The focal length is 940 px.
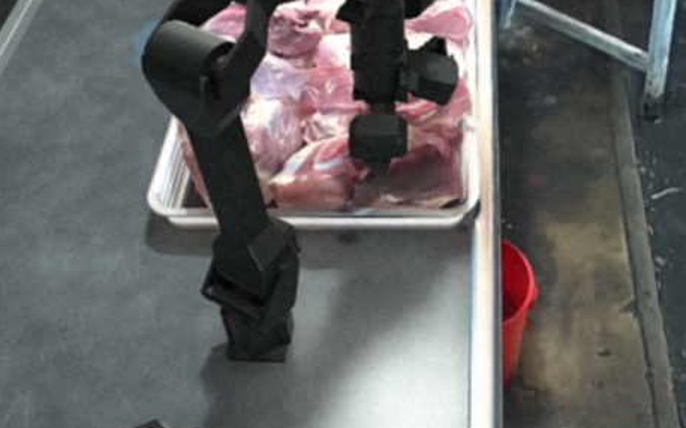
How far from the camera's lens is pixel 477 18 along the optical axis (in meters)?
1.320

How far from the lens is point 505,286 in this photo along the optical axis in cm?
180.5

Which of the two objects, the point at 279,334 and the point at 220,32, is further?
the point at 220,32

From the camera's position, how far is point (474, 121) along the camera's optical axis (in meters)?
1.169

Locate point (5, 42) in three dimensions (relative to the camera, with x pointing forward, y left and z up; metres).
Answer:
(1.429, 0.518, 0.263)

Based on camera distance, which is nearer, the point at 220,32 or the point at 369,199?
the point at 369,199

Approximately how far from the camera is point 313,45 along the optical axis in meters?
1.252

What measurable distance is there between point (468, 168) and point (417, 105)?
107mm

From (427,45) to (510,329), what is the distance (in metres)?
0.754

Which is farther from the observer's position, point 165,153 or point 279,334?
point 165,153

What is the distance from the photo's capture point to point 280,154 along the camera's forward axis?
109.3 cm

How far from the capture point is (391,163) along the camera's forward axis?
1060 millimetres

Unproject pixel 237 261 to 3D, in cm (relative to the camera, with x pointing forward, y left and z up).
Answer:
(92.3, 10.4, -4.7)

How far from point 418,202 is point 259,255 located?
0.262 m

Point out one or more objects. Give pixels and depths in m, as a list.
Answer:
- chopping block stand (661, 53): 2.204 m

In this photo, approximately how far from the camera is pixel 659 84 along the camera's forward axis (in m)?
2.270

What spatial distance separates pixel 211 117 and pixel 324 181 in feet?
1.005

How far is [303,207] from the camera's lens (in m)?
1.091
